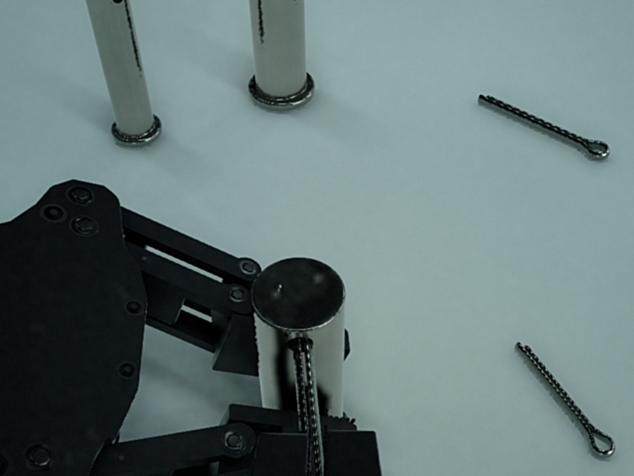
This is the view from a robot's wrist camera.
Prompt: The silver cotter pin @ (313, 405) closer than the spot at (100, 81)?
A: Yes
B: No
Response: A

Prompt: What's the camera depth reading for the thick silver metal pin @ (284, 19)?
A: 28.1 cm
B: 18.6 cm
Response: A

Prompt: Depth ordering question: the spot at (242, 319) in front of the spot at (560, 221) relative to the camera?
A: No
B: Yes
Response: B

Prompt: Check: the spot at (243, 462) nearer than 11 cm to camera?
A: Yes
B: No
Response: B

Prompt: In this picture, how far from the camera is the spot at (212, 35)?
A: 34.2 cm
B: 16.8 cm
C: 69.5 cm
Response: A

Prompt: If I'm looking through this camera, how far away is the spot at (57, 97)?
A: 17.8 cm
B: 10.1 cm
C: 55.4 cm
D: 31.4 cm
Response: D

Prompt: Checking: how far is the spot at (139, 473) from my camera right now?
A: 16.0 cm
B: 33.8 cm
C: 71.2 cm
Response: A

